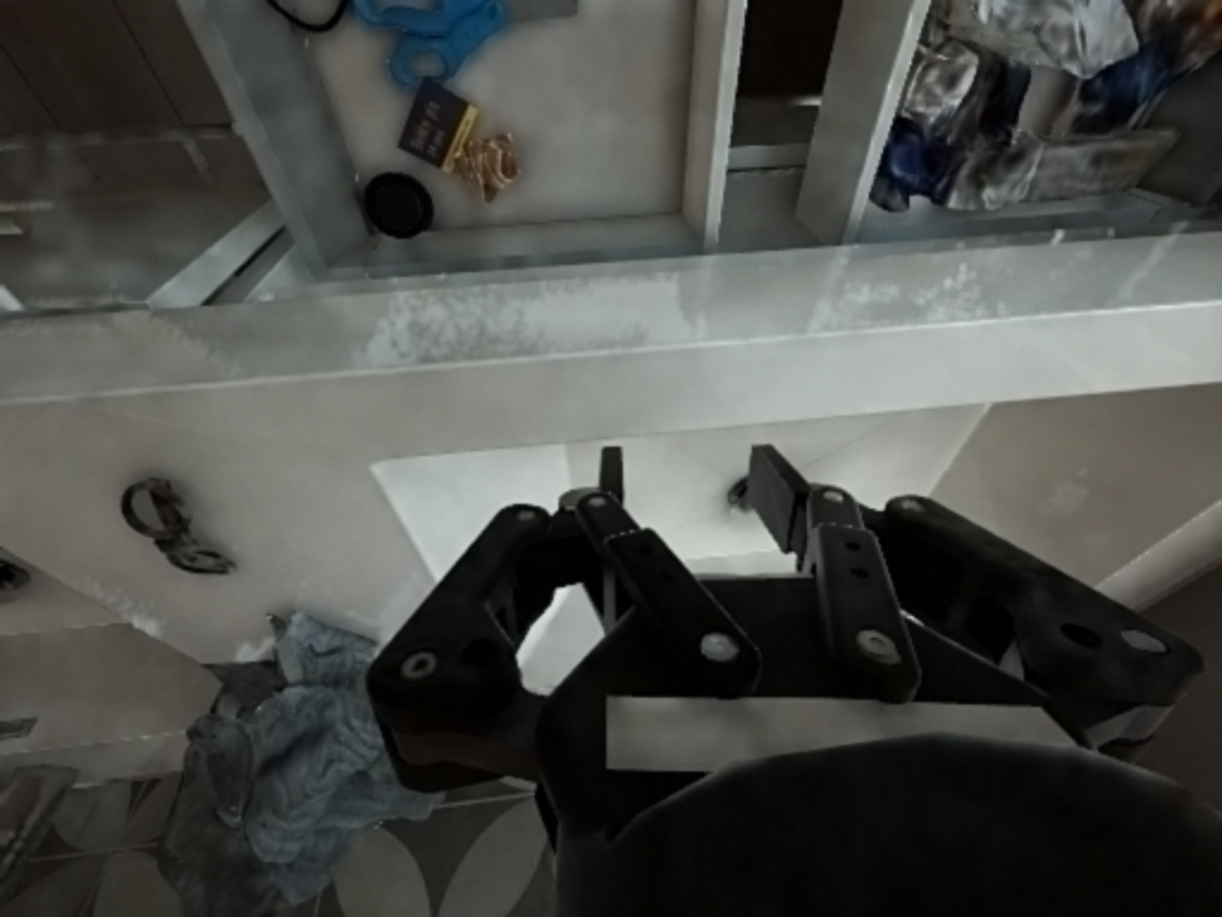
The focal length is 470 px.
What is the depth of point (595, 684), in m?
0.07
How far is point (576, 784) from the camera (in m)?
0.06
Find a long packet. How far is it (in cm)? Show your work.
Location: (1058, 168)
Edges: (1099, 136), (1103, 193)
Size in pixels = sqrt((1103 - 1099)**2 + (193 - 136)**2) = 57 px
True size ~ 4.4 cm
Depth = focal length * true size / size in pixels = 470 * 4.4 / 57 = 36.3 cm
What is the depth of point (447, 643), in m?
0.08
